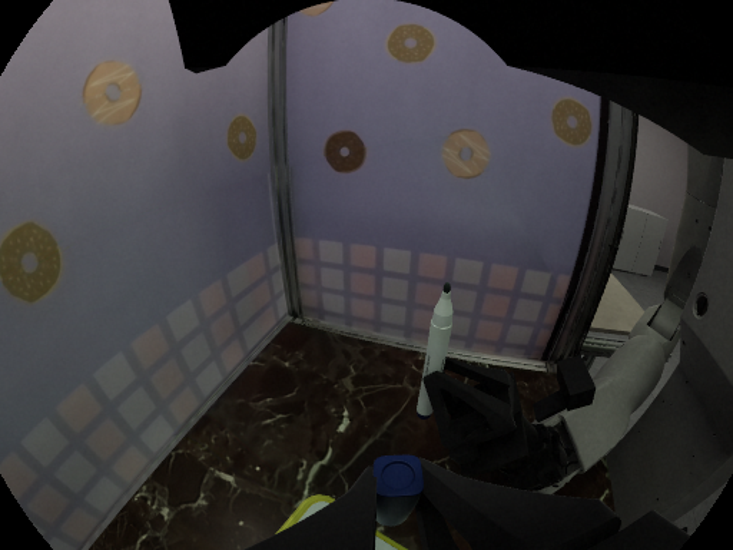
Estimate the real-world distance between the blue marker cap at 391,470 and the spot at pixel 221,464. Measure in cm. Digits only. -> 40.9
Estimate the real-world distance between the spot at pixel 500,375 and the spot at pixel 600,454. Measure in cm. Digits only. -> 21.0
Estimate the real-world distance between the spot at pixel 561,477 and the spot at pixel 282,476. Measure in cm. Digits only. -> 36.6
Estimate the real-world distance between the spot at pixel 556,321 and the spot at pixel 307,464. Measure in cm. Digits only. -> 58.2
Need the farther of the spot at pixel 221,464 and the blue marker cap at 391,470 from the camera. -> spot at pixel 221,464
